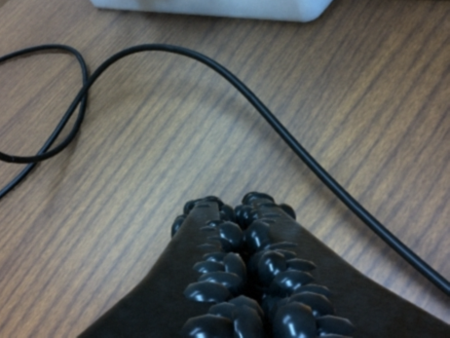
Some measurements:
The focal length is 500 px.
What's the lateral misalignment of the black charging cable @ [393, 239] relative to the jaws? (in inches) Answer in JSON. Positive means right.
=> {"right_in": 2.3}
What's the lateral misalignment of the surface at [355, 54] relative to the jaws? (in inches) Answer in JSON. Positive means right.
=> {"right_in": 2.9}
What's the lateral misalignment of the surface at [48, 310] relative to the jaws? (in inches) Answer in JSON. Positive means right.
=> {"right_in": -3.0}
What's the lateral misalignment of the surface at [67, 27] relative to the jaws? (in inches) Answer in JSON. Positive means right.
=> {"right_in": -4.5}
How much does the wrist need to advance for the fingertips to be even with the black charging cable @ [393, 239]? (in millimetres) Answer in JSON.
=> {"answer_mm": 63}
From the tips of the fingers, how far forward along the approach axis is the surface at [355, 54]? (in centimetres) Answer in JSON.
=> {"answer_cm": 17.9}
